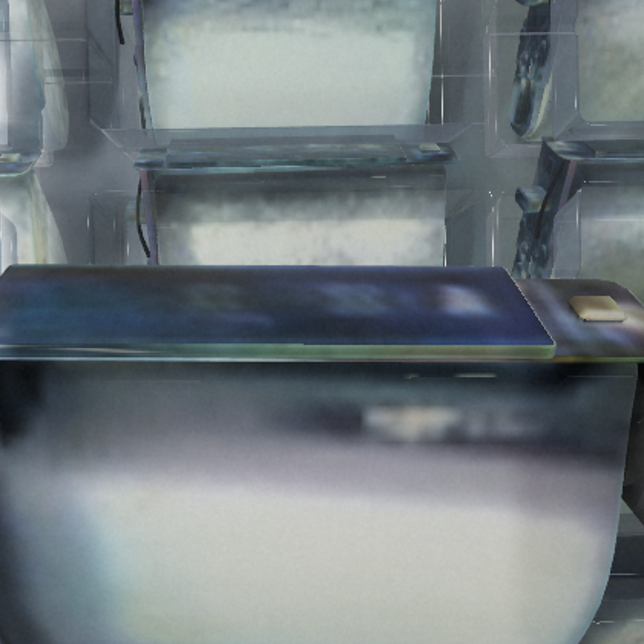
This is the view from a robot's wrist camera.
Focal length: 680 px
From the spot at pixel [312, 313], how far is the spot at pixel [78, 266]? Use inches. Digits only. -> 1.0
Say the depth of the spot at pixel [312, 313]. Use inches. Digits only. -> 2.5
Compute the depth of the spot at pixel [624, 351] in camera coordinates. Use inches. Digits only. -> 2.5
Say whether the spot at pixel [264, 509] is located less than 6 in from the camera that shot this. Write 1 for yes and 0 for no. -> 1
